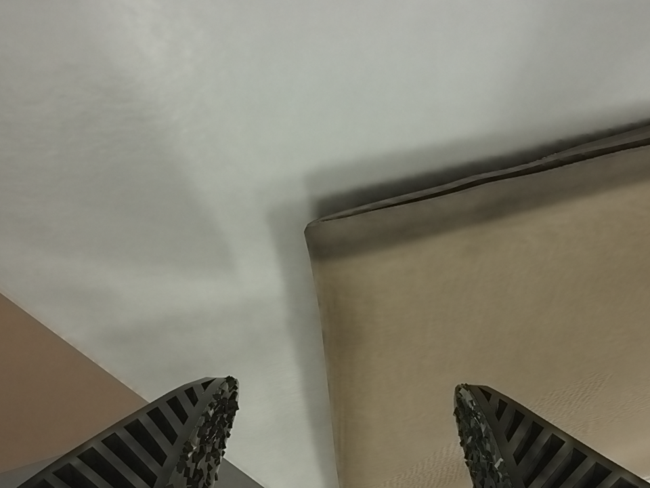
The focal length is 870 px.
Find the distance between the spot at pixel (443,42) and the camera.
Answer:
around 9.6cm
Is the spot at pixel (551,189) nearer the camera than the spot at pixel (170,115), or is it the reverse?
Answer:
the spot at pixel (170,115)
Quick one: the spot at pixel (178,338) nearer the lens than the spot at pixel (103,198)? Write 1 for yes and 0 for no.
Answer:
0
